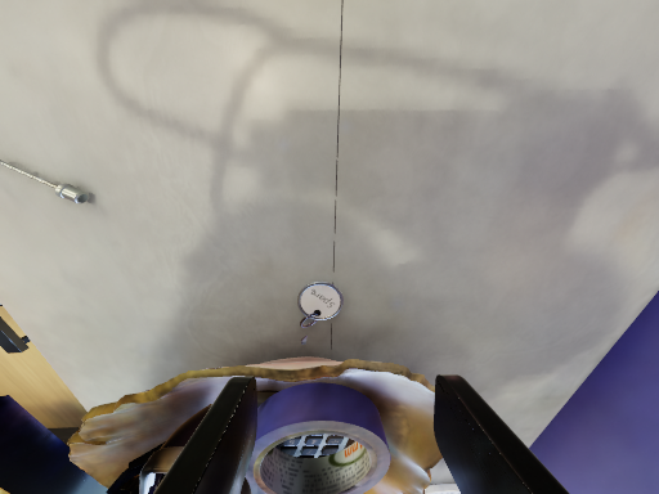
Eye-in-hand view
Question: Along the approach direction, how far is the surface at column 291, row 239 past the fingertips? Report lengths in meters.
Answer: 0.060 meters along the approach axis.

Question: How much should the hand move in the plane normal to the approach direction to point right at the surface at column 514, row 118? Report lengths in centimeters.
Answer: Move the gripper 8.3 centimeters to the right and 10.5 centimeters up.

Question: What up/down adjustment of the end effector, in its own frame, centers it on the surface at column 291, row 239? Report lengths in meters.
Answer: You'd move 0.047 meters up.

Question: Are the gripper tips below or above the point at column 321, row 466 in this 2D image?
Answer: In the 2D image, the gripper tips are above the point at column 321, row 466.

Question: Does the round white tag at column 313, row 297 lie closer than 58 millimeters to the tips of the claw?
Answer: no

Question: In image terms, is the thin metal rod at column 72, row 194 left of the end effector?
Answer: yes

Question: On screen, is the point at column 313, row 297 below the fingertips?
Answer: No.

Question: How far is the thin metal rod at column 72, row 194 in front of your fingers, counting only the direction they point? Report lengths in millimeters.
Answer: It's 43 millimeters.

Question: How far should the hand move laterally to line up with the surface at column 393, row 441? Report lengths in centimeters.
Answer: 4.2 centimeters to the right, roughly.

